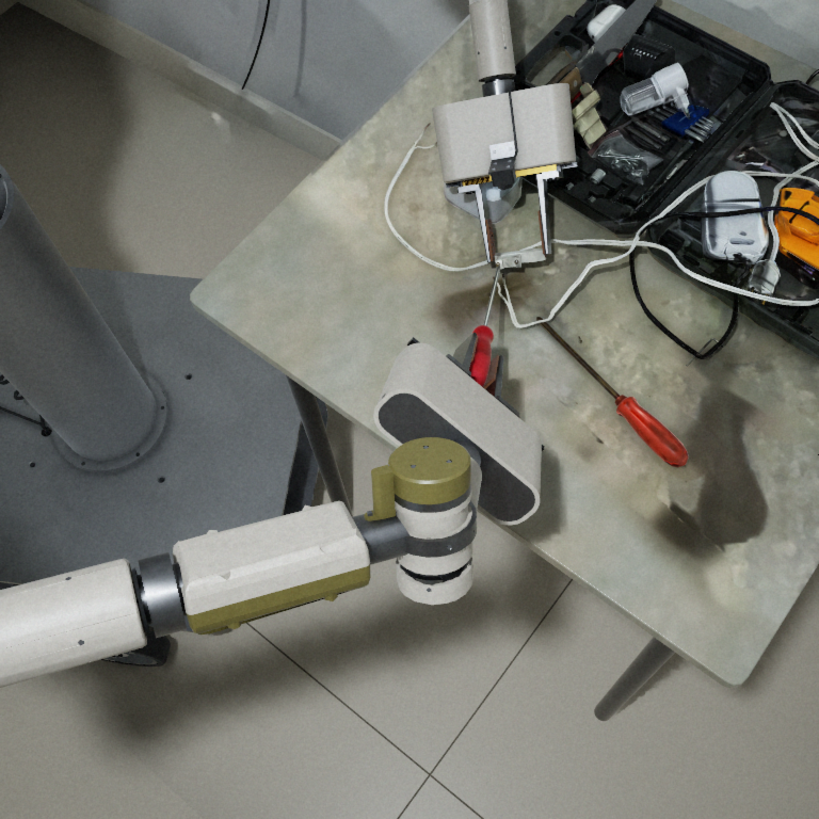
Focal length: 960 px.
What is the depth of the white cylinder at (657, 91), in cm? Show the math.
True size ~ 7.7 cm
Endpoints: (621, 91), (686, 91)
Size in the image = 686 - 621 = 65 px
Distance from the camera = focal length * true size / size in the image = 960 * 7.7 / 65 = 113.7 cm
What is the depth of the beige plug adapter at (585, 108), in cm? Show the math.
True size ~ 8.0 cm
Endpoints: (582, 85), (592, 147)
Size in the image = sqrt((592 - 582)**2 + (147 - 85)**2) = 63 px
Distance from the camera = focal length * true size / size in the image = 960 * 8.0 / 63 = 121.9 cm
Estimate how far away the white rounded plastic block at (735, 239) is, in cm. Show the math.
True size ~ 7.4 cm
Endpoints: (701, 243), (768, 237)
Size in the image = sqrt((768 - 701)**2 + (243 - 237)**2) = 67 px
Distance from the camera = focal length * true size / size in the image = 960 * 7.4 / 67 = 106.0 cm
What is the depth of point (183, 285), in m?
1.708
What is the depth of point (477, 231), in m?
1.163
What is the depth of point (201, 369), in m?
1.633
